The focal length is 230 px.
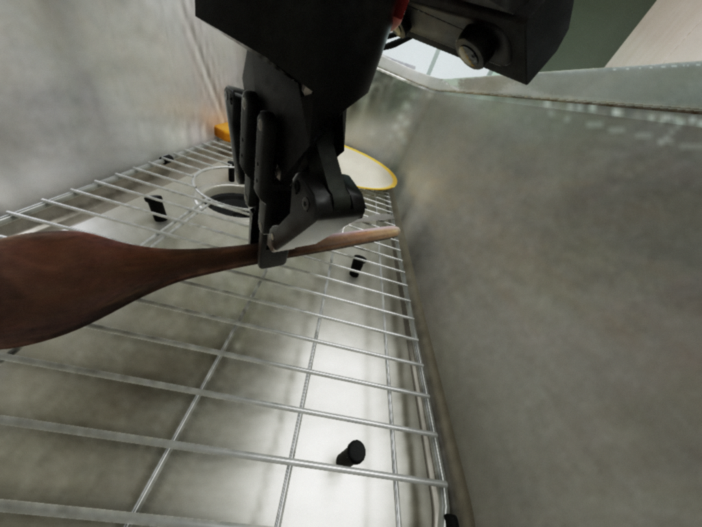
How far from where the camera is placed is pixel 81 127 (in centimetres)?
22.0

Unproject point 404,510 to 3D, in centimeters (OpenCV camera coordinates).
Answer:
(3.4, 15.7, 14.3)

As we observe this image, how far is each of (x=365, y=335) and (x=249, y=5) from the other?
0.229 m

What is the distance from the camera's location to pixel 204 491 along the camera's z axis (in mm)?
123

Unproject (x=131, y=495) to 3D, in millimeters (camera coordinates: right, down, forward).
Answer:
(-112, 118, 115)

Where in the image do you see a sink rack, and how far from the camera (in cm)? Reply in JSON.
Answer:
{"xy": [349, 457], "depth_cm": 12.9}

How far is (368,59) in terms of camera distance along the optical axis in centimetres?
8.6

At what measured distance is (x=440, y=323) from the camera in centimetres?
22.7

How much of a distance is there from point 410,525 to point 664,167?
23.8 centimetres

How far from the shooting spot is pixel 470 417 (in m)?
0.162

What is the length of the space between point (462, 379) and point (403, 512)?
93mm

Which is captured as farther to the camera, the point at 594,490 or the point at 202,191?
the point at 202,191

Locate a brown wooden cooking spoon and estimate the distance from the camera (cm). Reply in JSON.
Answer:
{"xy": [39, 280], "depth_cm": 11.3}

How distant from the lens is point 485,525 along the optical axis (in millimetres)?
129

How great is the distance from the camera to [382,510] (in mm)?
140

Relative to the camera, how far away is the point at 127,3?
0.227 m

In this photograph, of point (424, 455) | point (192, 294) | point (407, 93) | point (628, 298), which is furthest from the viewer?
point (407, 93)

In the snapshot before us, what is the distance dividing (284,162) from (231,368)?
0.510 ft

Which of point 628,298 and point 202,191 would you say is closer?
point 628,298
